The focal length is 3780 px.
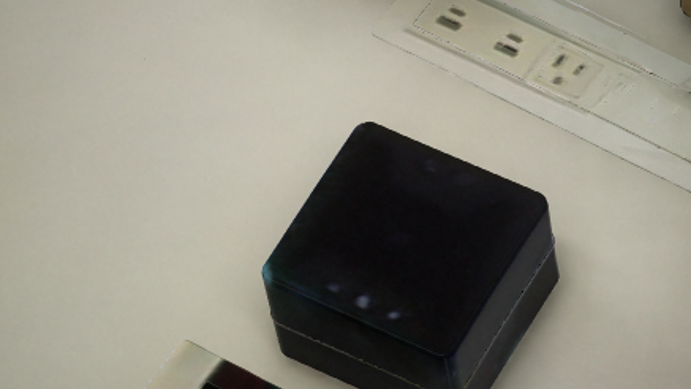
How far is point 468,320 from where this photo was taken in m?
1.926

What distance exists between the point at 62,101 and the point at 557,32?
0.918 ft

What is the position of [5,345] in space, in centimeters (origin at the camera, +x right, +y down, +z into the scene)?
(-18.2, 8.1, 202.2)

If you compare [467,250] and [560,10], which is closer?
[467,250]

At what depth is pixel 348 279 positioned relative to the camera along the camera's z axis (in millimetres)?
1944

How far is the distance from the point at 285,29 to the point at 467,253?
9.50 inches

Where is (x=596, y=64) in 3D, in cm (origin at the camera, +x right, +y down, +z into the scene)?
(14.0, -7.3, 210.1)

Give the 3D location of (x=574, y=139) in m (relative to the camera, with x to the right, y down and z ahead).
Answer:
(0.126, -0.030, 2.073)

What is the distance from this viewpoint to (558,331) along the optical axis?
6.563 feet

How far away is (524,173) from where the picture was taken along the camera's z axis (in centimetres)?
206.3

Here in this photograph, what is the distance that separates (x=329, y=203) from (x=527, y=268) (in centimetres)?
10.9

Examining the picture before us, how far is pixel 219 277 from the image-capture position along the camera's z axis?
203.7 cm

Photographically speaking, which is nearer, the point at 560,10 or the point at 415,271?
the point at 415,271

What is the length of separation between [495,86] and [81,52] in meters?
0.236

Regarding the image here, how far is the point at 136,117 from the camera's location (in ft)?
6.906

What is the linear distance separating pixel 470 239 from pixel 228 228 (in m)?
0.162

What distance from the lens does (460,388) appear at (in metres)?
1.941

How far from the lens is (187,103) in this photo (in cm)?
210.8

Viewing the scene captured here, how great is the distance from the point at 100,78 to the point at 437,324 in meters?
0.301

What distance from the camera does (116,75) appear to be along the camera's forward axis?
212.4cm
